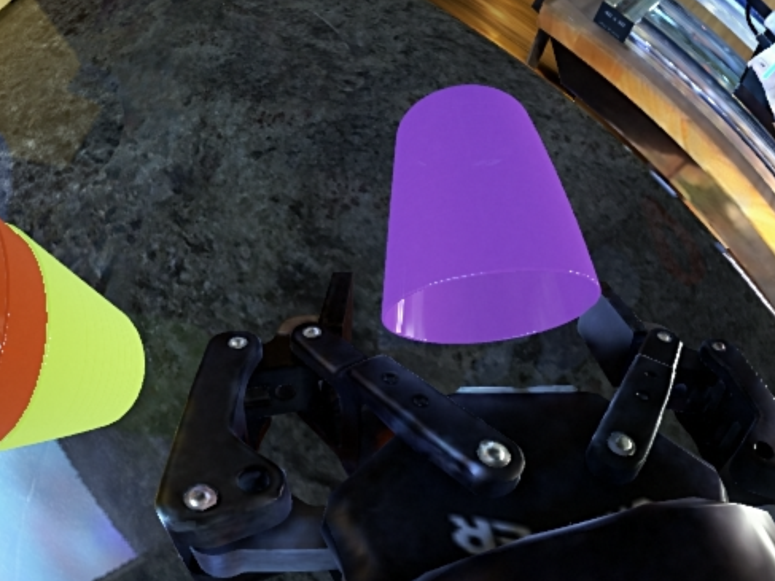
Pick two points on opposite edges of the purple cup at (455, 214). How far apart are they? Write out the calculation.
Real size ~ 6.2 cm
Opposite edges: (389, 214), (574, 214)
Size in pixels = 574 - 389 = 185 px
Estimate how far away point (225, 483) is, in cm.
6.9
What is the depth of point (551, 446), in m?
0.080
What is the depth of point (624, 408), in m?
0.079
